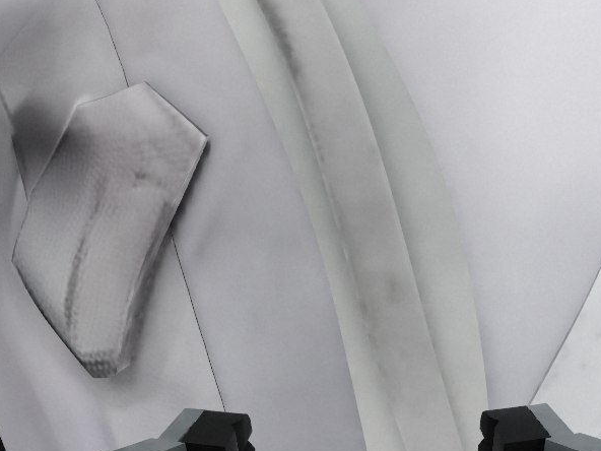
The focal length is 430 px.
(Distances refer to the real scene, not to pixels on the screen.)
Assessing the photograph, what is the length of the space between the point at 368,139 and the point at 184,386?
15.4 centimetres

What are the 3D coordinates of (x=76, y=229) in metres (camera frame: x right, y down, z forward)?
(-0.121, 0.001, 0.208)

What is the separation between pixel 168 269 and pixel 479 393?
0.536 feet

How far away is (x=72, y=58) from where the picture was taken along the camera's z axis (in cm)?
21.2

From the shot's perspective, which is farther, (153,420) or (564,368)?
(153,420)

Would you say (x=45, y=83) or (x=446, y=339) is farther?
(x=45, y=83)

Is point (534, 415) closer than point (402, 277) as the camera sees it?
Yes

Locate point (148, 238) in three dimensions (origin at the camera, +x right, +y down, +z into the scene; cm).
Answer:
(-7.2, 0.6, 19.3)

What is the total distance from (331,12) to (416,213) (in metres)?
0.104

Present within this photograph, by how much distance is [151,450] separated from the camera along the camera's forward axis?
0.068 m

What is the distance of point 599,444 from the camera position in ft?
0.176

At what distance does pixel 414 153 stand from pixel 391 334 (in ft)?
0.269

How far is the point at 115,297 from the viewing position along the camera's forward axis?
194mm

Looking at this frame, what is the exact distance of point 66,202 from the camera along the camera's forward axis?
0.214 metres

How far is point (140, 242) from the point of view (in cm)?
19.4

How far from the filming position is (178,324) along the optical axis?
0.206 meters

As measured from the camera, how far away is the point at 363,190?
0.182 metres
